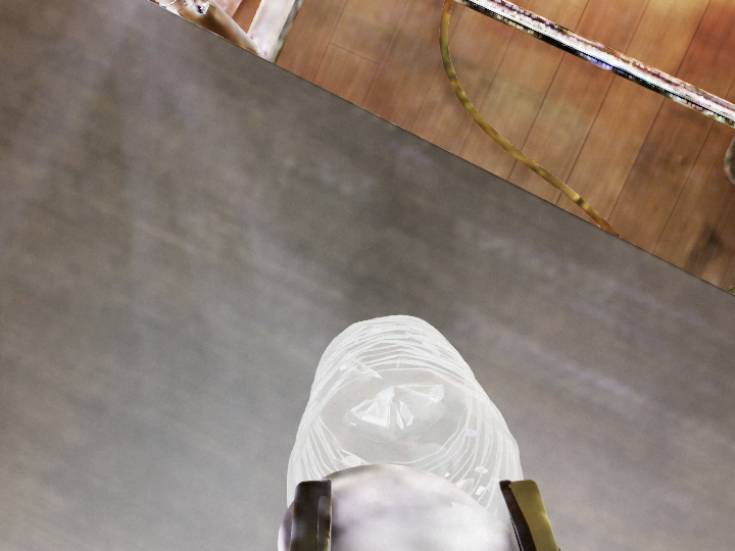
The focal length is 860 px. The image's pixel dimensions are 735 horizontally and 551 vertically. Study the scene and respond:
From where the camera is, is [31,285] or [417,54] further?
[417,54]

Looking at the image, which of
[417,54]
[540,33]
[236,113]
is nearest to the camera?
[236,113]

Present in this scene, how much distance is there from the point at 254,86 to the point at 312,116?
2.9 centimetres

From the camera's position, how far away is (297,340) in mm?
393

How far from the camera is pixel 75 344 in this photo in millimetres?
396

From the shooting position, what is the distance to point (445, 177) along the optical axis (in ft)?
1.260

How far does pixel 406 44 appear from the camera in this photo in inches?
32.39

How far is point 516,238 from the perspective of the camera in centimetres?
38.6

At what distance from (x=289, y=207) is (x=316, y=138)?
0.033 meters

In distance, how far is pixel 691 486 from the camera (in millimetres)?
394

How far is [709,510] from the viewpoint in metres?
0.395

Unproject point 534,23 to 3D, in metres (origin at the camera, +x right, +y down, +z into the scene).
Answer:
(0.136, -0.205, 0.702)

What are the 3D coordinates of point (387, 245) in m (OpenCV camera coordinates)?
(0.009, -0.014, 0.388)

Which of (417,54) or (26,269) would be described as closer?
(26,269)

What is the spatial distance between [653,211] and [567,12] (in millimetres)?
207

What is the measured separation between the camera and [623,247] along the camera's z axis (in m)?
0.385

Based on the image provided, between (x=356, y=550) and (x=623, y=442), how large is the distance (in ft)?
0.865

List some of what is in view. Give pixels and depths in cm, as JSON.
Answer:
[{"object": "clothes rack", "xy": [623, 67], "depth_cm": 70.5}]
